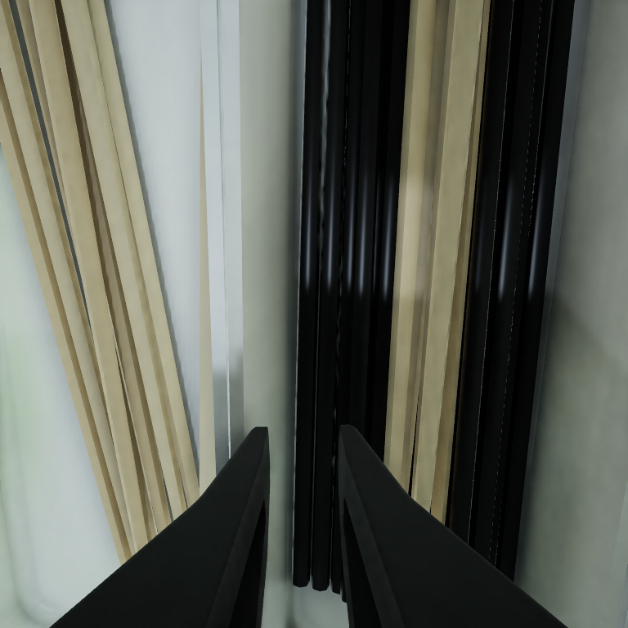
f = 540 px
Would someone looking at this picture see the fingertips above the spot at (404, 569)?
Yes.
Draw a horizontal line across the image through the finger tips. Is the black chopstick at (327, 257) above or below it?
The black chopstick at (327, 257) appears above the finger tips in the image.
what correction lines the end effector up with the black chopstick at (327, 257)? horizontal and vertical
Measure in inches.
Move 0.3 inches to the right and 1.0 inches up.
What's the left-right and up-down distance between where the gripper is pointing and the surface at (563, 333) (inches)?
Move 2.6 inches to the right and 0.4 inches up.
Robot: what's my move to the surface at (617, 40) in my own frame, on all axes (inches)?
Shift 2.7 inches to the right, 3.1 inches up and 1.5 inches forward.
